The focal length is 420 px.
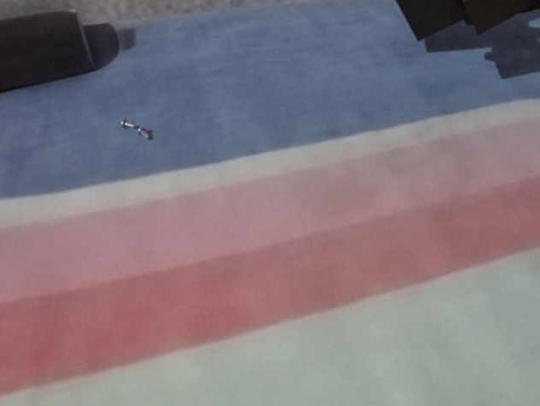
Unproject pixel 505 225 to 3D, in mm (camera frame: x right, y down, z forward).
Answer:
(65, 6, 111)

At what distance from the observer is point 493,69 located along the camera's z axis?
157 millimetres

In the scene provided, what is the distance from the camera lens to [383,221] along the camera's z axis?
113mm

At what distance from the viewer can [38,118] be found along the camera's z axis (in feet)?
0.480

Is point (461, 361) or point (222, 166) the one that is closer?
point (461, 361)

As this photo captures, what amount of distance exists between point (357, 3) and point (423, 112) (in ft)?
0.256

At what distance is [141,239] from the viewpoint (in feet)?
0.370

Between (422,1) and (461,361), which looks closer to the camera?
(461,361)

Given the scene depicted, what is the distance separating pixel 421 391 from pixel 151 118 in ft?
0.374

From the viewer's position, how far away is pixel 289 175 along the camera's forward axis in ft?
0.411

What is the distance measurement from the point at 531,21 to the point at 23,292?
8.41 inches

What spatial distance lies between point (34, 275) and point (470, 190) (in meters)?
0.118

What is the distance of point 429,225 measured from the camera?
0.112m

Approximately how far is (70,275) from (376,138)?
9.6cm

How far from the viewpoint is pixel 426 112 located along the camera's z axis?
5.58 inches

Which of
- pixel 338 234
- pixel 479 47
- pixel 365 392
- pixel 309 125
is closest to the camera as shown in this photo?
pixel 365 392

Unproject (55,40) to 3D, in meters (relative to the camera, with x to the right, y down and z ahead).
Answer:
(-0.074, -0.057, 0.155)

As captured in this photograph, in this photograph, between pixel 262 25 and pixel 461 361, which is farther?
pixel 262 25

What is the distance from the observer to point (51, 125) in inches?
5.65

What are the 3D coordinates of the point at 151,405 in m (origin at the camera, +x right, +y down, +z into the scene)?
(-0.024, 0.041, 0.087)

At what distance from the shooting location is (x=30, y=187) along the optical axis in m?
0.126

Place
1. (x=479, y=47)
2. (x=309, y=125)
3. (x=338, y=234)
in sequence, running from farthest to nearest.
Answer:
1. (x=479, y=47)
2. (x=309, y=125)
3. (x=338, y=234)

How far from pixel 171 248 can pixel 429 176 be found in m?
0.077
